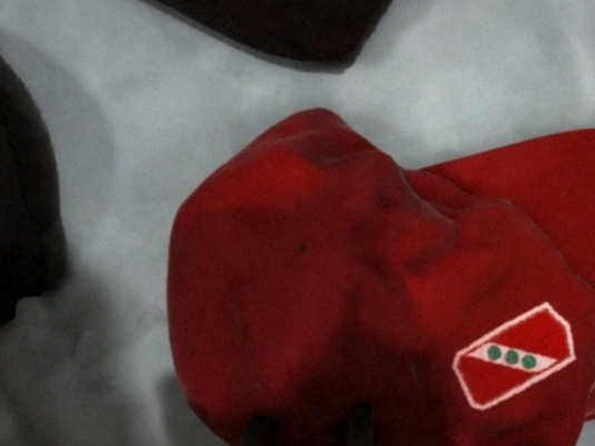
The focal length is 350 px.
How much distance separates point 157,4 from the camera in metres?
0.20

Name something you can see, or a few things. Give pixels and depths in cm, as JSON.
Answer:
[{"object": "red cap", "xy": [556, 304], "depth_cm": 12.8}]

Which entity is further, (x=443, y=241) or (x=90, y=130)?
(x=90, y=130)

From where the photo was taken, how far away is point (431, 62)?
0.18 meters

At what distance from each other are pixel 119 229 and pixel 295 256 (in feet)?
0.43

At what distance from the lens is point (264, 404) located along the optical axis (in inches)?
4.37

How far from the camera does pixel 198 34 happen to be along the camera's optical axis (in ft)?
0.65

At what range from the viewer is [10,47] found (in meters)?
0.21

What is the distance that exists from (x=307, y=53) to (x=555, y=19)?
0.12 m

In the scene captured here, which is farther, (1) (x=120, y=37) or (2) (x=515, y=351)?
(1) (x=120, y=37)

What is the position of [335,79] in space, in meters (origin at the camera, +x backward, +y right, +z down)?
(-0.191, 0.024, -0.073)

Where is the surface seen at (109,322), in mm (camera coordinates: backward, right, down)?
(-210, -95, 56)

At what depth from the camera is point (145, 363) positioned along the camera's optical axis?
0.20 metres

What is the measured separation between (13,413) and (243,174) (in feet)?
0.66

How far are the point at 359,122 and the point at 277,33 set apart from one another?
56 millimetres

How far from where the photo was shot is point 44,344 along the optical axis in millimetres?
211

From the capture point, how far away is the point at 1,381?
0.22 m

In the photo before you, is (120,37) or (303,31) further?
(120,37)
